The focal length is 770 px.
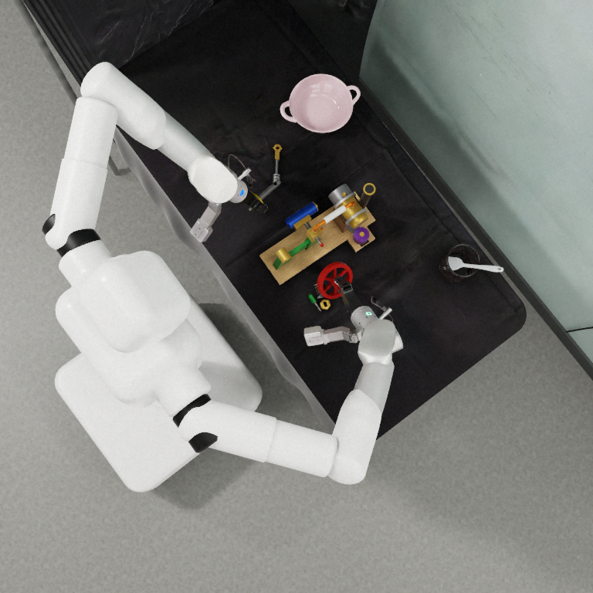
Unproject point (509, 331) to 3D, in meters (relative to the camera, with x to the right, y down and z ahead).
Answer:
(0.566, 0.093, 2.055)

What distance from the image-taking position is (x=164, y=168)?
81.85 inches

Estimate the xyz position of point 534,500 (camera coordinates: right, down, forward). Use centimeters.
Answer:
(83.8, 71.9, 271.9)

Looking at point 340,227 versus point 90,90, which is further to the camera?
point 340,227

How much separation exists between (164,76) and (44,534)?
1579mm

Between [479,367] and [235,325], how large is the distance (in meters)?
0.894

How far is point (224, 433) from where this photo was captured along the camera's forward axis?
146.9 cm

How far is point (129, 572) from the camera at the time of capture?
2617 mm

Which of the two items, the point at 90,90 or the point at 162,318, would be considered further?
the point at 90,90

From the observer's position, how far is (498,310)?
6.766ft

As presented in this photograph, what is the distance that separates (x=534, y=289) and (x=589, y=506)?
0.786 meters

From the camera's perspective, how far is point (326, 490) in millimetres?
2690

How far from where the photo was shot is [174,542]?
2.639 m

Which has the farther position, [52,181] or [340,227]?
[52,181]

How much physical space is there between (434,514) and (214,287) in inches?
43.85

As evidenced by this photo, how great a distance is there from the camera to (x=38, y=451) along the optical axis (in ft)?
8.743

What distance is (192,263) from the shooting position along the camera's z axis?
9.163ft
